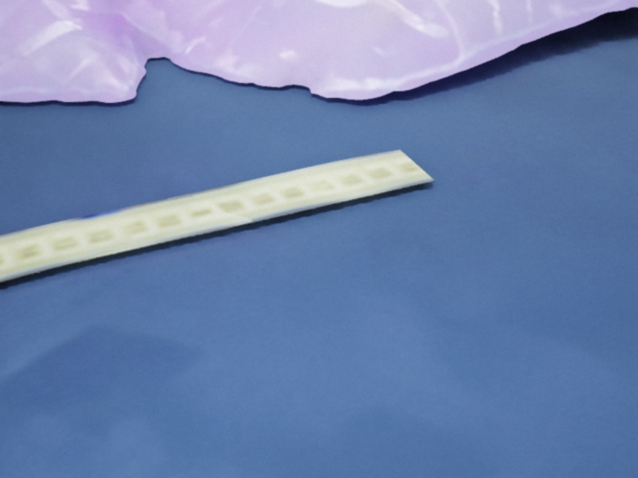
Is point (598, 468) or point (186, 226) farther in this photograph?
point (186, 226)

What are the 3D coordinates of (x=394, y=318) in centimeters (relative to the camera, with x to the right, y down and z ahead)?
(2.0, 2.1, 25.7)

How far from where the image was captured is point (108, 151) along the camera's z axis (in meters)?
0.317

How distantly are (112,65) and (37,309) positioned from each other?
0.123 m

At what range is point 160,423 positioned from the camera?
0.731 feet

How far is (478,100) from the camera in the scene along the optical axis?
358mm

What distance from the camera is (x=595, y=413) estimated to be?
23.2 centimetres

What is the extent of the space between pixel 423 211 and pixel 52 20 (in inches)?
6.01

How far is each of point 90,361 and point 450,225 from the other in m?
0.114

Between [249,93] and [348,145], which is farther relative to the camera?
[249,93]

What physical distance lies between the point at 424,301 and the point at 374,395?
0.128 ft

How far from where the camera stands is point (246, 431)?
0.729ft

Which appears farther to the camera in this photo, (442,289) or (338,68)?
(338,68)

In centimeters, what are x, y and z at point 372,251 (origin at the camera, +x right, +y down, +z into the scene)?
(1.5, 0.3, 28.0)

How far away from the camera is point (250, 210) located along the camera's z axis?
11.39 inches

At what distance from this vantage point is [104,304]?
10.07 inches

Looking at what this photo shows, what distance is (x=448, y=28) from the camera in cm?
36.5

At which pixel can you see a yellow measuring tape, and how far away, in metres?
(172,212), 0.287 metres
